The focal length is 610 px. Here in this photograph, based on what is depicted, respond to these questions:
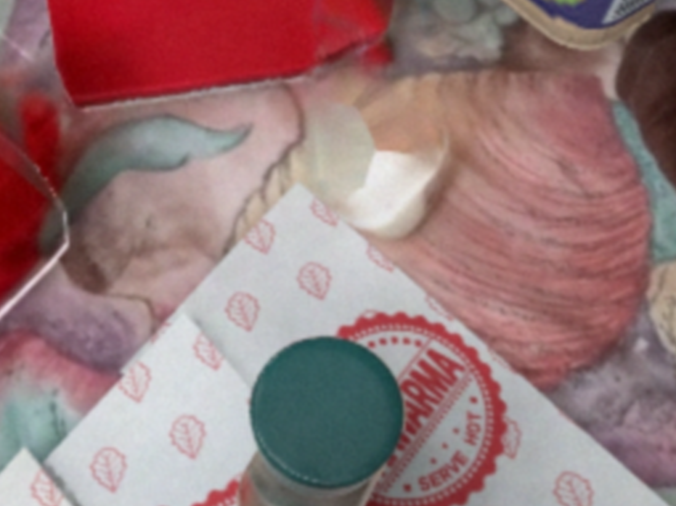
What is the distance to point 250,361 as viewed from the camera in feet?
0.749

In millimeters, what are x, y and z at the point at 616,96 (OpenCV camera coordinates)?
(122, -67, 297)

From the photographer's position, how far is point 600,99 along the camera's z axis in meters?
0.296

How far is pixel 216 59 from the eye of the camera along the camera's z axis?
0.926ft

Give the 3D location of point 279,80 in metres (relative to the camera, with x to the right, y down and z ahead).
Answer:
(-0.031, -0.078, 0.297)

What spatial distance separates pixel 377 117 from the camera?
11.35 inches

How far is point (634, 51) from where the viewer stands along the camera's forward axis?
12.02 inches

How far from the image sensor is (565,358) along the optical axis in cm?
23.9

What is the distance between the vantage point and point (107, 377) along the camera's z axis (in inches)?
9.06

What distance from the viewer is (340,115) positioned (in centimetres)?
28.9

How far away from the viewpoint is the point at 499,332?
243 mm
